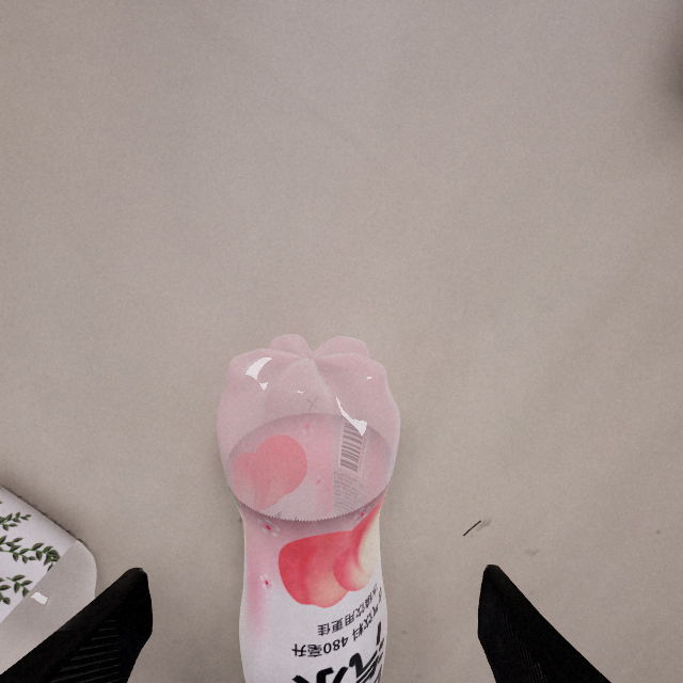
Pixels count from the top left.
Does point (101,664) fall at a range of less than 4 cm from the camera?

No.

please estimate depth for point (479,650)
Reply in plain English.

I'd say 20.8 cm.

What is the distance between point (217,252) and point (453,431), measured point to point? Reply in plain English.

13.2 cm

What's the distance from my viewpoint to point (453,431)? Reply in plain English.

Its depth is about 16.2 cm.

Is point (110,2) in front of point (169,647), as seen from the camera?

Yes.

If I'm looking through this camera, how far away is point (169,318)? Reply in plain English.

15.6 cm, roughly.

